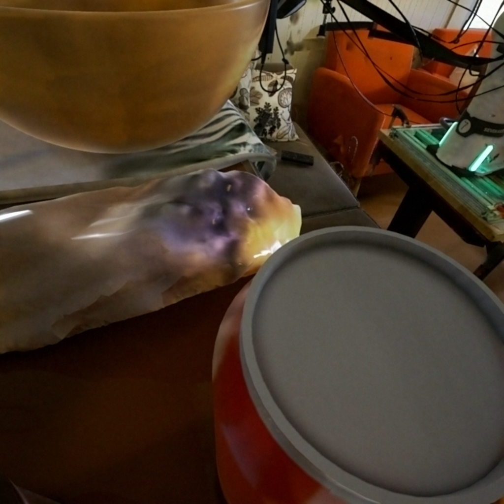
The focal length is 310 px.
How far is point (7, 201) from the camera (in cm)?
24.7
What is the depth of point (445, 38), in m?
1.85
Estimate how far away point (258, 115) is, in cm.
157.2
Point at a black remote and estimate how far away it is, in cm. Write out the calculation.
Pixel: (306, 158)
Endpoints: (281, 154), (313, 161)
Size in pixels = sqrt((313 - 281)^2 + (161 - 154)^2) = 33 px
Actual size: about 16.2 cm
Depth = focal length * actual size / size in pixels = 310 * 16.2 / 33 = 152.2 cm
